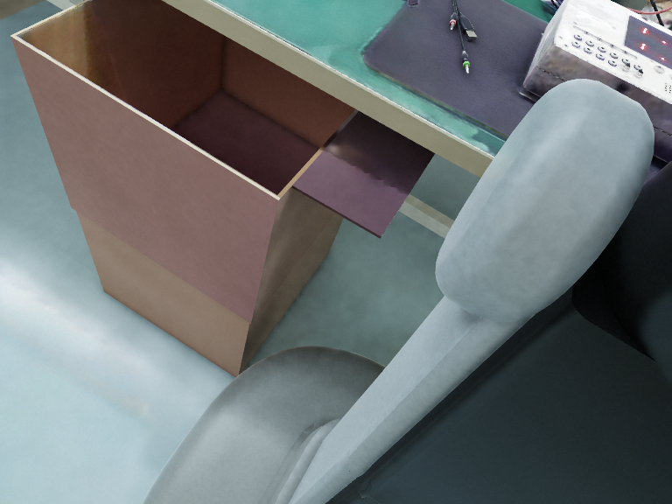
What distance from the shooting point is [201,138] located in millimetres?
962

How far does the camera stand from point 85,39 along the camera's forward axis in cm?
64.7

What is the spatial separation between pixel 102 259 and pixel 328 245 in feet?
1.647

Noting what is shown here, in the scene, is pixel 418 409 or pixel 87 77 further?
pixel 87 77

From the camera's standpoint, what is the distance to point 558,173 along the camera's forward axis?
0.683 feet

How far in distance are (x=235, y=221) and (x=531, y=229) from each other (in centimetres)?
43.6

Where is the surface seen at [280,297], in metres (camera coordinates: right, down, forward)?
(-0.110, 0.091, 0.949)

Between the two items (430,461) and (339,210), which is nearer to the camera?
(430,461)

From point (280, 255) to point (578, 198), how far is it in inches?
20.50

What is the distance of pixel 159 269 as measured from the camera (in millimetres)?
829

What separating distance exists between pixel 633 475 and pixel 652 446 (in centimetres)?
2.8

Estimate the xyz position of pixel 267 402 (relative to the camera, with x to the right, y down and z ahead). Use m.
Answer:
(-0.108, 0.236, 0.752)

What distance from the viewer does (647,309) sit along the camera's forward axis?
21.6 cm

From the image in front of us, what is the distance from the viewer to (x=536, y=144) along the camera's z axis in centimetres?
21.8

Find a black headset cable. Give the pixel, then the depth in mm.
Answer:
(461, 21), 623 mm

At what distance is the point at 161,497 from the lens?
2.183ft

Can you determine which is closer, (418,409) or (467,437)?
(467,437)

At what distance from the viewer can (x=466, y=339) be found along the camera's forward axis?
27.8 centimetres
